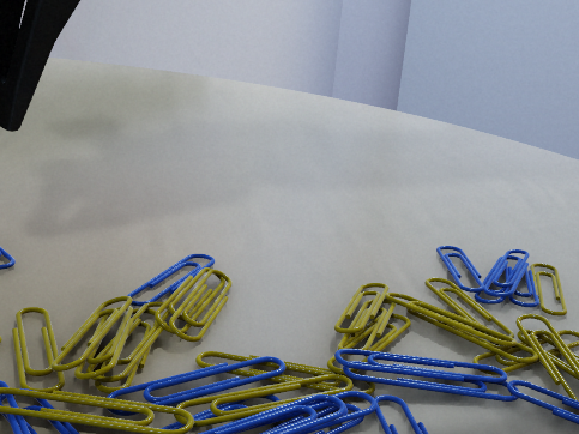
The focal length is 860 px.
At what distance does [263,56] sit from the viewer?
6.902 ft

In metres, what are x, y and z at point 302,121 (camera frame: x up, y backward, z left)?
(0.064, -0.569, -0.009)

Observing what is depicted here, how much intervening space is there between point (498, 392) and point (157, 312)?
0.101 metres

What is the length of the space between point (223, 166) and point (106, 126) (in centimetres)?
9.6

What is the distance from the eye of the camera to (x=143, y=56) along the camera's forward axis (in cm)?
153.6

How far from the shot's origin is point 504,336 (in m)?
0.264

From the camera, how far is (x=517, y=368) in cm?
25.2

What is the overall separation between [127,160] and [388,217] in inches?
5.48

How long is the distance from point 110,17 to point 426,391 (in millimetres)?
1273

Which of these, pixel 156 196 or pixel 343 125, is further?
pixel 343 125

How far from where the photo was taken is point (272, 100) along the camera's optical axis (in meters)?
0.633

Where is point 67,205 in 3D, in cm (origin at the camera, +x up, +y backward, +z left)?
(0.5, -35.9, 9.2)

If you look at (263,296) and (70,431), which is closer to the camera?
(70,431)

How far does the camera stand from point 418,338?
0.269m

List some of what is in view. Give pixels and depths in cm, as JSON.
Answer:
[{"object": "yellow paper clip", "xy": [107, 326], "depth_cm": 24.3}]

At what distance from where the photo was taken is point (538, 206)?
42.7 centimetres

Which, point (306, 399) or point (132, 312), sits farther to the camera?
point (132, 312)

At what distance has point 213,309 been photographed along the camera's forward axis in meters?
0.270
